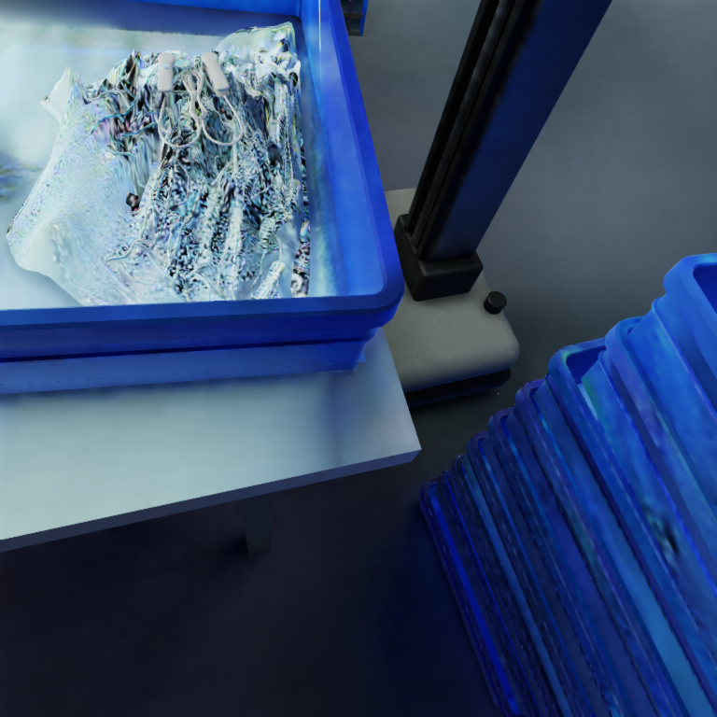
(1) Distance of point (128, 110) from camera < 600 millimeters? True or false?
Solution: True.
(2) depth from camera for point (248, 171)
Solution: Approx. 386 millimeters.
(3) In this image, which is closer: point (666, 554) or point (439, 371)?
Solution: Point (666, 554).
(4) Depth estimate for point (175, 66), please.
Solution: Approx. 377 millimeters.
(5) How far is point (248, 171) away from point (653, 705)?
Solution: Approx. 614 millimeters.
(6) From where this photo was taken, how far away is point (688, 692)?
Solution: Approx. 473 millimeters.
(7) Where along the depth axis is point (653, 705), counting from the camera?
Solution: Approx. 516 millimeters.
